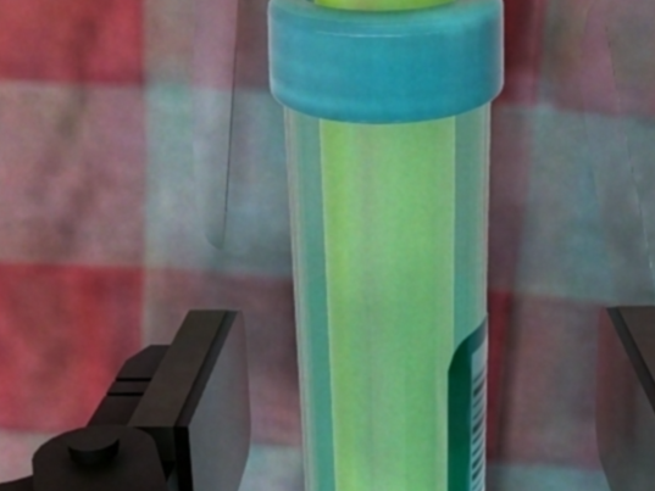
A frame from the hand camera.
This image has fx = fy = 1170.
At what distance from the camera does the water pump near 409,339 appear? Round it. Answer in a sentence. The distance from the camera to the water pump near 409,339 is 15 centimeters.
Need the farther of the point at 106,462 and the point at 217,458 from the camera. Answer in a sentence. For the point at 106,462 versus the point at 217,458, the deeper object is the point at 217,458.
I want to know how far the water pump near 409,339 is from the point at 645,394. Round it. Answer in a sentence. As the crow flies, the water pump near 409,339 to the point at 645,394 is 3 centimeters.
Please tell me the depth of the point at 436,6 as seen from the camera. Round it. Answer in a sentence. Along the camera's viewing axis, the point at 436,6 is 13 centimeters out.
